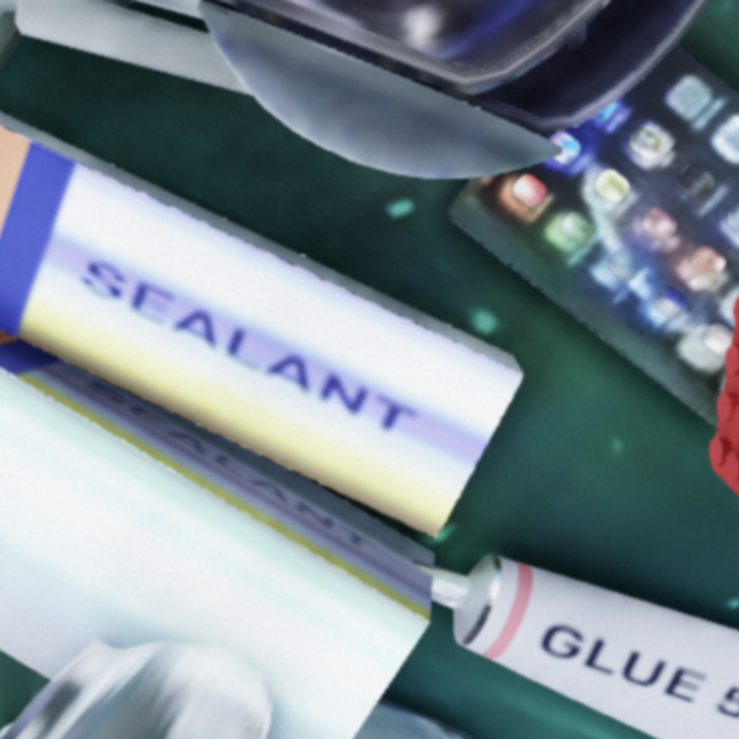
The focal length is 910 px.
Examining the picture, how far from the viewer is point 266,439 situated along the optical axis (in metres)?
0.28

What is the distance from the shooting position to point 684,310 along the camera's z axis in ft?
0.97

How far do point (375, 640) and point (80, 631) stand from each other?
9.5cm

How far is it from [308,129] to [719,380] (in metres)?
0.18

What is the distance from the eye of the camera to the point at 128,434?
274 millimetres

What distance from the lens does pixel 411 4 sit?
0.600 ft

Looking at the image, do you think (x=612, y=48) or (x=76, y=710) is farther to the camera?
(x=76, y=710)

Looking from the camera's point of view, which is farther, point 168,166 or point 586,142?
point 168,166

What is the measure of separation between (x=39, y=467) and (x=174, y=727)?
0.09 meters

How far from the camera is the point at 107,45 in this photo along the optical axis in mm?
276

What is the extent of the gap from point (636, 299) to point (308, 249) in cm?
10.8

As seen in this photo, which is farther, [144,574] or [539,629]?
[539,629]

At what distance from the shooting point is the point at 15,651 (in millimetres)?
282

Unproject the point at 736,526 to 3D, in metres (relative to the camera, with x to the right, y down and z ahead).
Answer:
(0.124, 0.054, 0.316)

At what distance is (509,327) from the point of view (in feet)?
1.03

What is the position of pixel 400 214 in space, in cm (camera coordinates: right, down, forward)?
(1.0, -5.1, 31.2)

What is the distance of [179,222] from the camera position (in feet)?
0.91
